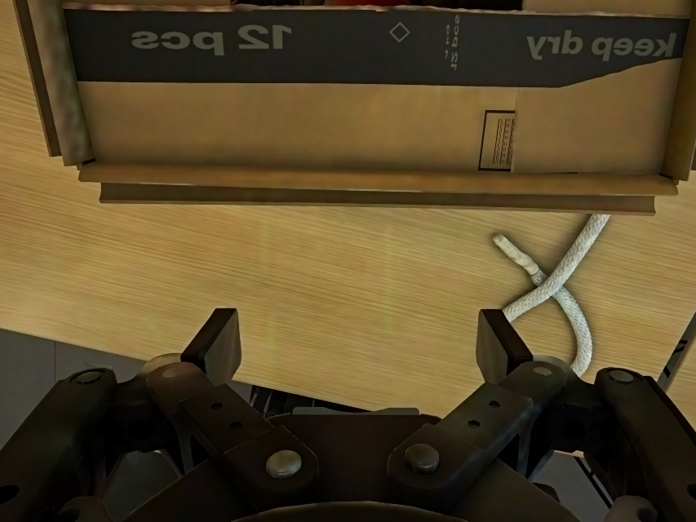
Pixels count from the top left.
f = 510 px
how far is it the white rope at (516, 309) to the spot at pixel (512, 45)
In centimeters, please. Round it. 37 cm
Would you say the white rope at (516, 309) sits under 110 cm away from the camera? Yes
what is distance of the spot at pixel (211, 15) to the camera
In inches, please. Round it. 10 in
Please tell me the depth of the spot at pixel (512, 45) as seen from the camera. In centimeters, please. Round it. 26 cm
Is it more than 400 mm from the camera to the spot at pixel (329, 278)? Yes
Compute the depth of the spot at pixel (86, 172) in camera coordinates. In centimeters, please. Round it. 28 cm
